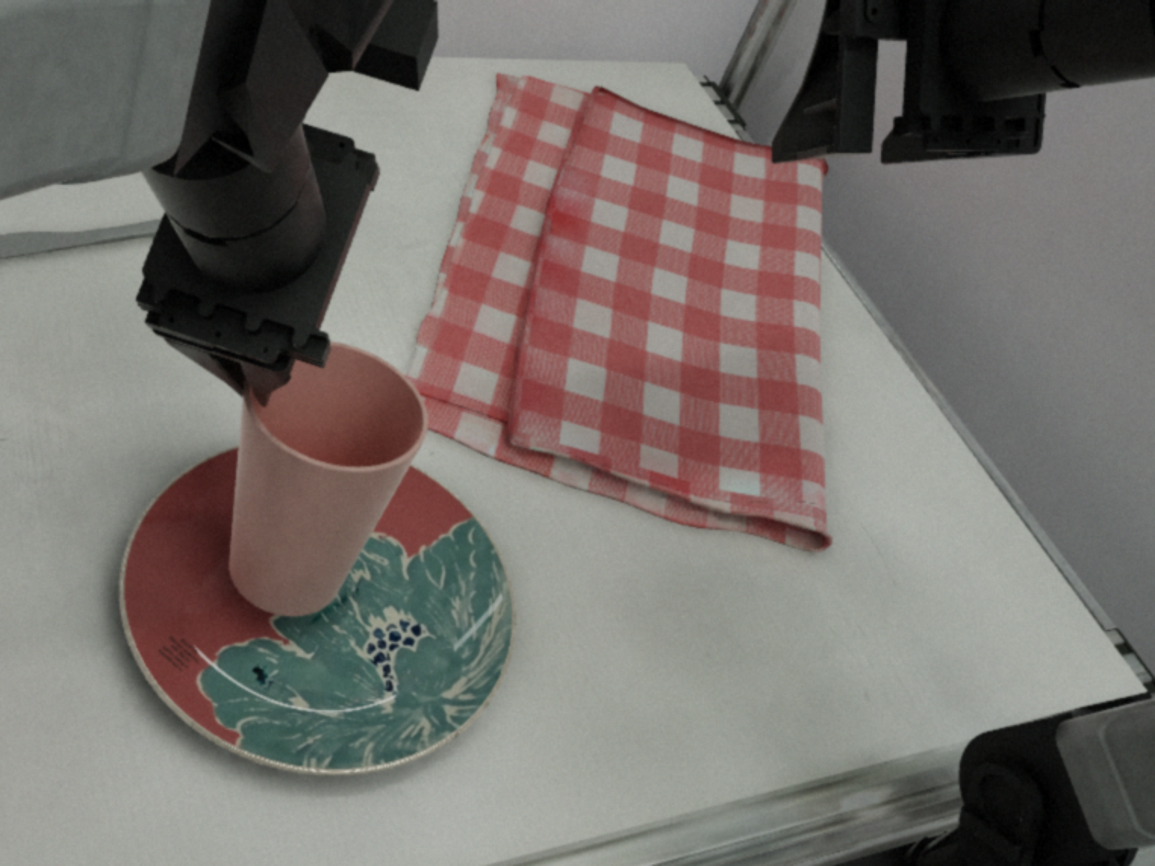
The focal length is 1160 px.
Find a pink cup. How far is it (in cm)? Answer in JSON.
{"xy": [338, 439], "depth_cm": 60.3}
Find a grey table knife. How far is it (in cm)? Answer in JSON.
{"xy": [14, 249], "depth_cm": 77.2}
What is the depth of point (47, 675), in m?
0.59
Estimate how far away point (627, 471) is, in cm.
76.8
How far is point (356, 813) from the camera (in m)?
0.59
